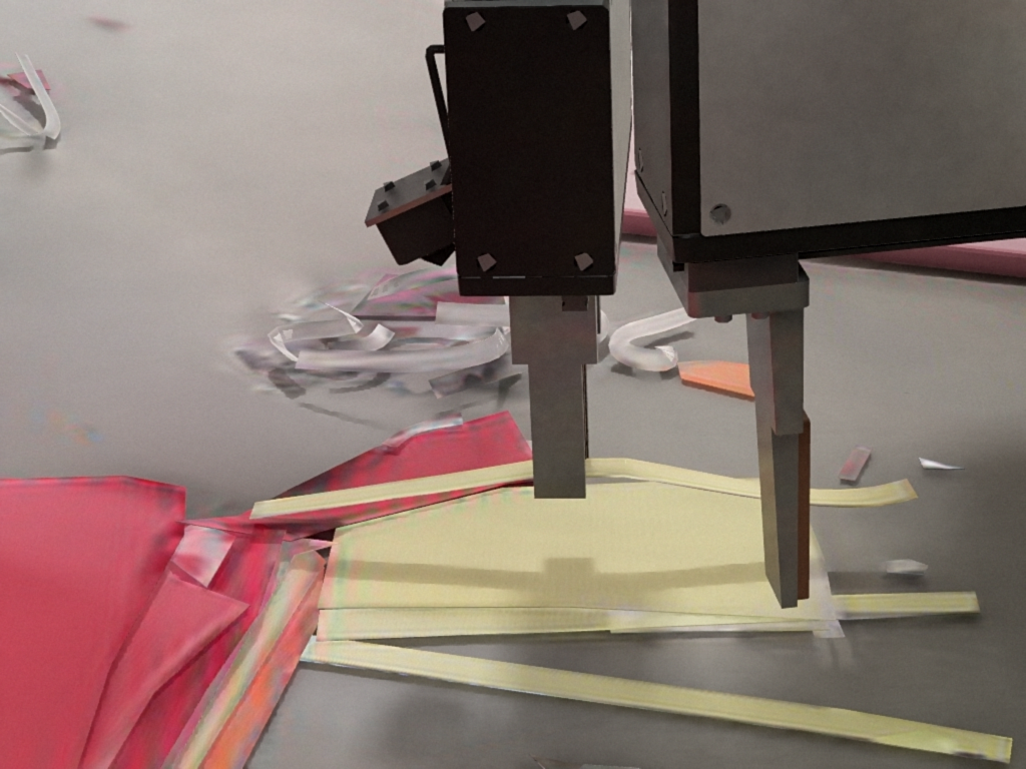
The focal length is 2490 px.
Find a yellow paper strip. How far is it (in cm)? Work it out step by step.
Position in the image: (363, 629)
Edges: (317, 625), (721, 615)
Apparent size = √((721 − 317)² + (625 − 615)²) = 404 px
True size ≈ 12.3 cm
Depth = focal length × true size / apparent size = 2490 × 12.3 / 404 = 75.8 cm
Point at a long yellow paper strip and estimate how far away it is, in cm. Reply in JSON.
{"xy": [525, 473], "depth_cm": 78.5}
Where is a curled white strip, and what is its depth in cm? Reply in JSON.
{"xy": [661, 322], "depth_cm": 94.6}
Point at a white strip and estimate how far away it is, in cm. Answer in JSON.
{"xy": [34, 78], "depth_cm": 123.1}
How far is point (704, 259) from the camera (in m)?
0.516
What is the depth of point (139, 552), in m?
0.781
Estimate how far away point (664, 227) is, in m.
0.522
